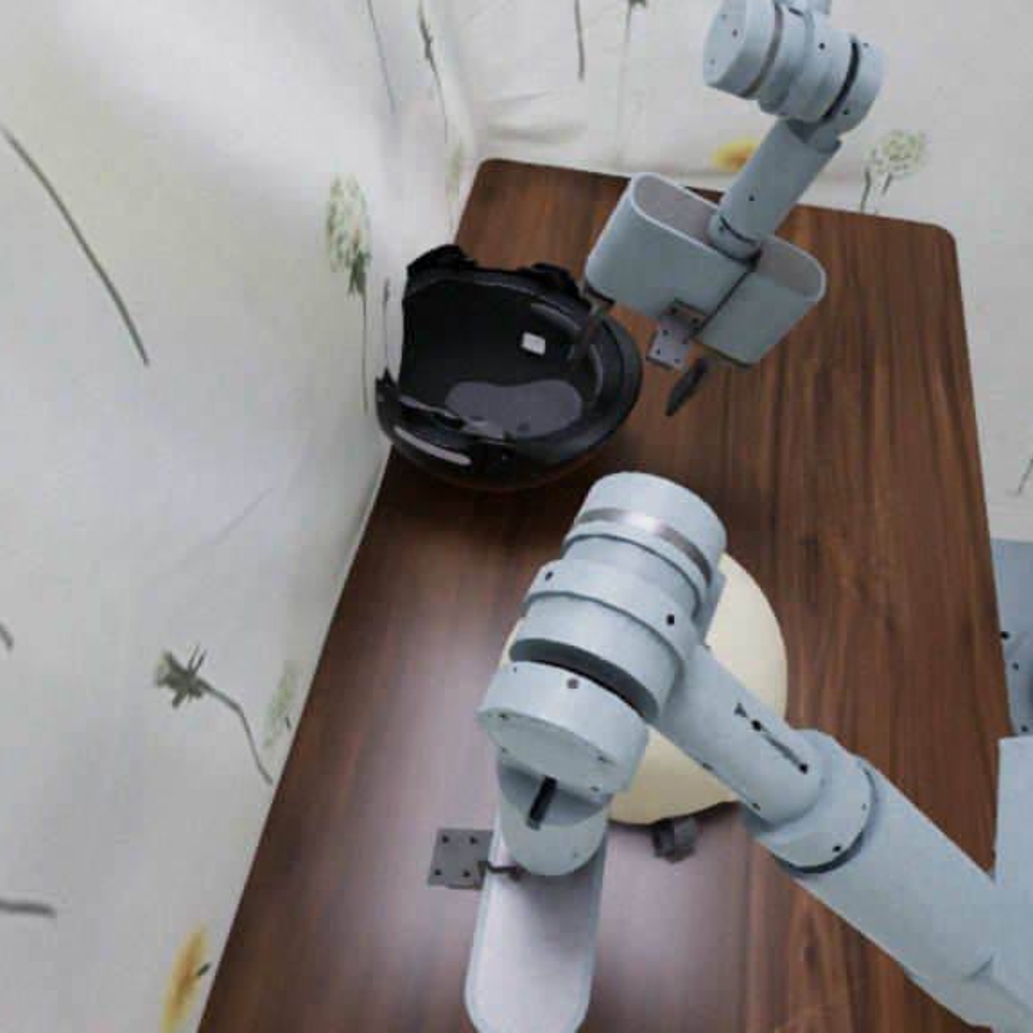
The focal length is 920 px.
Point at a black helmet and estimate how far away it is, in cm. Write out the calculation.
Position in the image: (503, 339)
Edges: (478, 489), (543, 262)
Apparent span = sqrt((543 - 478)^2 + (489 - 262)^2) = 236 px
Physical span ≈ 22.5 cm
Depth = focal length * physical span / apparent span = 920 * 22.5 / 236 = 87.7 cm
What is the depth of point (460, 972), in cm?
65.3
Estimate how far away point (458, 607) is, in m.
0.807
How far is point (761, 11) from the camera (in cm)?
48.7
